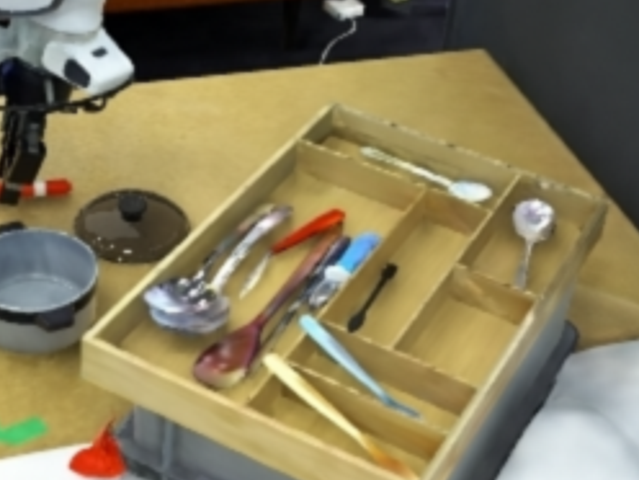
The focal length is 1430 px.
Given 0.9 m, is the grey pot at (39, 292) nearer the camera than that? no
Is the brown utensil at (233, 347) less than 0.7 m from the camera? no
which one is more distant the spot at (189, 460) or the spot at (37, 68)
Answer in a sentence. Of the spot at (189, 460) and the spot at (37, 68), the more distant from the viewpoint is the spot at (37, 68).
